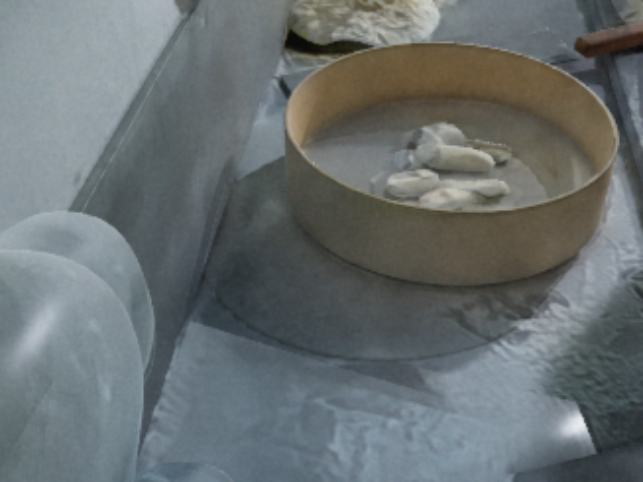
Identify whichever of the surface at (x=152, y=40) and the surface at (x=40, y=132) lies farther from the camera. The surface at (x=152, y=40).
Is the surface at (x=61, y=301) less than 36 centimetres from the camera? Yep.
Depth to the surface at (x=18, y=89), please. 39.3 centimetres.
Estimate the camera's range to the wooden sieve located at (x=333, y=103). 89.9 centimetres.
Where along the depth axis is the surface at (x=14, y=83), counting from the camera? 38.9 centimetres.
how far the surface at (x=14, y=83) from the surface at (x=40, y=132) 3.5 centimetres.
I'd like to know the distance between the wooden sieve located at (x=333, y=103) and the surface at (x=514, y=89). 18.8 centimetres.
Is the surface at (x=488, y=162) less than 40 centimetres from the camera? Nope.
